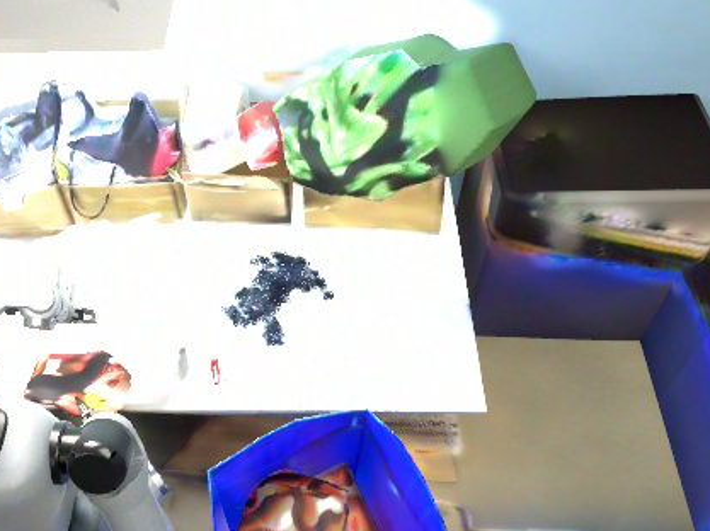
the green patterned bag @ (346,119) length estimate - 2.3ft
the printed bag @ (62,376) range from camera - 6.5ft
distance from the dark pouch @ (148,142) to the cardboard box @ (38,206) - 1.2ft
